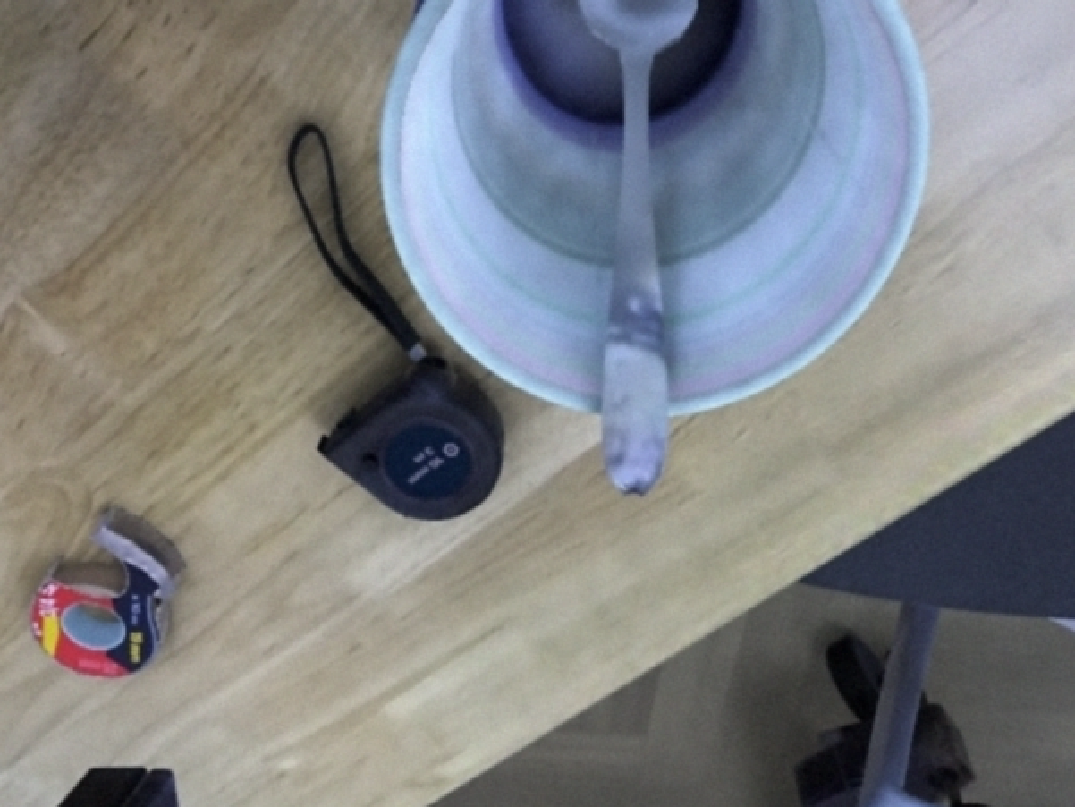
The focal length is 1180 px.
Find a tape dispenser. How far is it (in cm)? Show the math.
Position in the image: (142, 578)
Endpoints: (51, 563), (167, 629)
Size in the image = sqrt((167 - 51)^2 + (629 - 563)^2) = 133 px
Real size ≈ 6.0 cm
Distance from the camera = focal length * real size / size in the image = 1180 * 6.0 / 133 = 53.2 cm
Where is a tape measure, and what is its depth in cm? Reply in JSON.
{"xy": [419, 441], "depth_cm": 47.3}
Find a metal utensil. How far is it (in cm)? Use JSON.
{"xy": [630, 371], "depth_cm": 22.4}
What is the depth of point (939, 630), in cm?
148.0
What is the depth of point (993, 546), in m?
0.822
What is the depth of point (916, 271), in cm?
46.4
